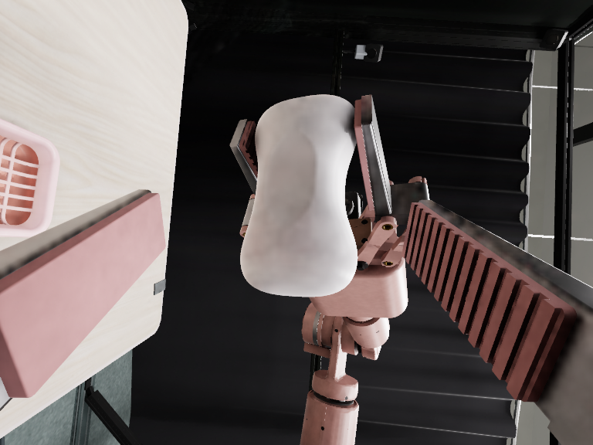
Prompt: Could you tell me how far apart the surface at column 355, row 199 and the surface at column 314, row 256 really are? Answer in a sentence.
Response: The 3D distance between the surface at column 355, row 199 and the surface at column 314, row 256 comes to 134 millimetres.

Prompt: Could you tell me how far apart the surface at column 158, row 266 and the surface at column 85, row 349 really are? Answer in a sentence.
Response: The 3D distance between the surface at column 158, row 266 and the surface at column 85, row 349 comes to 184 millimetres.

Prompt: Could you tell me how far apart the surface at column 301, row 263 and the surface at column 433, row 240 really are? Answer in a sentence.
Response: The 3D distance between the surface at column 301, row 263 and the surface at column 433, row 240 comes to 46 millimetres.

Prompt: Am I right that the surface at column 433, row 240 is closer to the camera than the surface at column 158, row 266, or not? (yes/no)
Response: yes

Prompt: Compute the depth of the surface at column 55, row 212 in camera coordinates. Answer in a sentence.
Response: From the viewpoint of this photo, the surface at column 55, row 212 is 294 millimetres away.

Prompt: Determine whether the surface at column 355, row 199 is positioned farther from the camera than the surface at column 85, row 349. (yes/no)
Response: no

